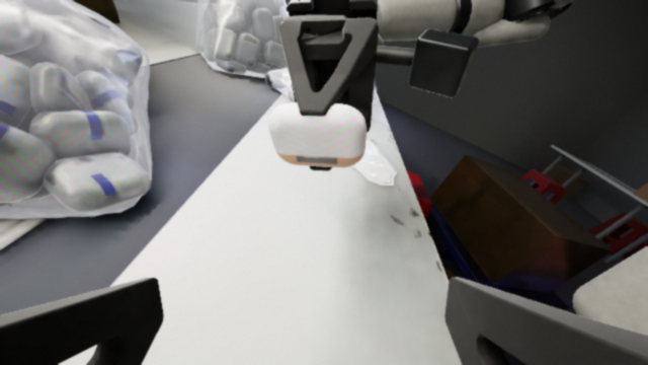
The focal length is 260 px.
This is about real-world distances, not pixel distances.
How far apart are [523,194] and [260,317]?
6.064 feet

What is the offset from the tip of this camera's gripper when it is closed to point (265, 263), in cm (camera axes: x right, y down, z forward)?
(-4.4, 3.7, 14.8)

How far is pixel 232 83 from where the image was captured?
0.519 meters

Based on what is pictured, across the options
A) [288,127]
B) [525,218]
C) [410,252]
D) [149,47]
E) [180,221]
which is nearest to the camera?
[288,127]

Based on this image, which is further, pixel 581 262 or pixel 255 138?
pixel 581 262

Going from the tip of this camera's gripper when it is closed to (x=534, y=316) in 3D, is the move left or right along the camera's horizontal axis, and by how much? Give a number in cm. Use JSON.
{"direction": "right", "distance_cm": 4.1}

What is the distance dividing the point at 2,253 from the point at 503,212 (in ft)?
5.764

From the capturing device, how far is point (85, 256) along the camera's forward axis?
0.171 metres

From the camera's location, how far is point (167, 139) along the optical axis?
0.985ft

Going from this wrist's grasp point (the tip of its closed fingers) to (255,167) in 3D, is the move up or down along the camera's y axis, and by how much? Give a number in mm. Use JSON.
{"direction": "up", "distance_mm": 51}

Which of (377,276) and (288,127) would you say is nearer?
(288,127)

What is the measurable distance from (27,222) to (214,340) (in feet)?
0.486

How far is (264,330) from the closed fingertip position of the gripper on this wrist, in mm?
131

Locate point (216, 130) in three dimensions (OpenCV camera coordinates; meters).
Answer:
(-0.151, -0.073, 0.358)

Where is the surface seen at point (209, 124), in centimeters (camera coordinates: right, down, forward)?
(-16.3, -8.2, 36.3)

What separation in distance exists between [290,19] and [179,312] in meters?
0.208

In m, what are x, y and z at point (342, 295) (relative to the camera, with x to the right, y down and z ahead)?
(0.017, 0.100, 0.227)

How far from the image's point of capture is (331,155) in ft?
0.536

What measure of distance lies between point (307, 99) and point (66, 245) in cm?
18.7

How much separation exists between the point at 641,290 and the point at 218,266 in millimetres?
332

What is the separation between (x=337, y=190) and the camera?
1.183 feet

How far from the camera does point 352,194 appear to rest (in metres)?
0.368

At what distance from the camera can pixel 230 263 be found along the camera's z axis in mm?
208

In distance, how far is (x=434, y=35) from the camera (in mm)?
197

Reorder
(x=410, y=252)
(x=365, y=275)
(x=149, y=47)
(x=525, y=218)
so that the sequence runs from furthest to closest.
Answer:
(x=525, y=218) → (x=149, y=47) → (x=410, y=252) → (x=365, y=275)

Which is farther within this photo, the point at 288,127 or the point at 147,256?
the point at 147,256

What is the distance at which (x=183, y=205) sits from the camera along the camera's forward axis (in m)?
0.234
